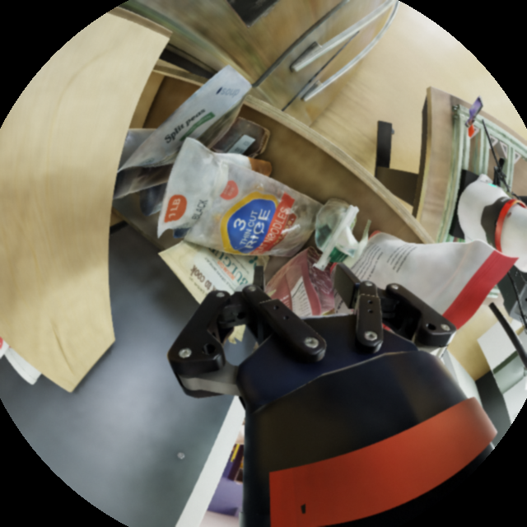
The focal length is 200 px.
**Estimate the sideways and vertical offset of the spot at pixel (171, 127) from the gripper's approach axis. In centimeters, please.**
11.9 cm to the left, 13.6 cm up

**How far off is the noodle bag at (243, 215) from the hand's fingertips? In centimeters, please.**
approximately 14.5 cm

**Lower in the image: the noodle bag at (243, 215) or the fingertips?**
the fingertips

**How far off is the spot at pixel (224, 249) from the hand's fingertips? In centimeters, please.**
approximately 15.9 cm

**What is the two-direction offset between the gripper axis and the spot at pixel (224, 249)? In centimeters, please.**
8.8 cm to the left, 2.1 cm down

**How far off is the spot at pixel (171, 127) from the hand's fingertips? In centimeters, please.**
approximately 18.5 cm

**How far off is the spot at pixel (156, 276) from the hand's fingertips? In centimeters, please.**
approximately 30.8 cm

